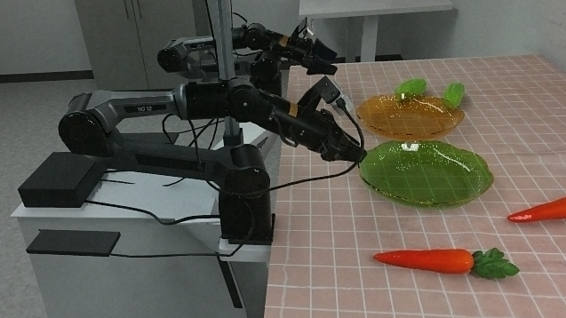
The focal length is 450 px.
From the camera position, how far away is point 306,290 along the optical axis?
709mm

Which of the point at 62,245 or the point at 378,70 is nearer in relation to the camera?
the point at 62,245

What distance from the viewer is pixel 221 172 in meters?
0.74

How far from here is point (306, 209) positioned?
90.0 cm

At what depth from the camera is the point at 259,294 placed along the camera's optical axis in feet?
4.47

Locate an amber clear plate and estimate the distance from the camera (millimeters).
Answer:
[418,110], 1268 millimeters

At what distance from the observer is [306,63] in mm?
1228

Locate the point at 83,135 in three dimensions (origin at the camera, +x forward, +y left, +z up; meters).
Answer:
(0.649, 0.301, 0.036)

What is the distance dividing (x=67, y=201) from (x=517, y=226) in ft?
3.21

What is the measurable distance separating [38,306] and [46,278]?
0.64 m

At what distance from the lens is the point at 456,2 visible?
2.51m

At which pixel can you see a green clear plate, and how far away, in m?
(399, 166), 1.024 m

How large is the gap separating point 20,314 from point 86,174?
0.89 m

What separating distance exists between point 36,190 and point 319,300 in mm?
787

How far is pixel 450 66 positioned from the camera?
5.185 feet

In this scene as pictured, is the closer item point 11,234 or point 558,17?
point 558,17

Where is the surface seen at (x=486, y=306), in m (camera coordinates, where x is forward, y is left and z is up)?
(0.679, -0.286, -0.213)

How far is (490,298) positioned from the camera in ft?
2.27

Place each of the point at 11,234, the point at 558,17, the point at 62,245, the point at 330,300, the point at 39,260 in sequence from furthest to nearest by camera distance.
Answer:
1. the point at 11,234
2. the point at 558,17
3. the point at 39,260
4. the point at 62,245
5. the point at 330,300
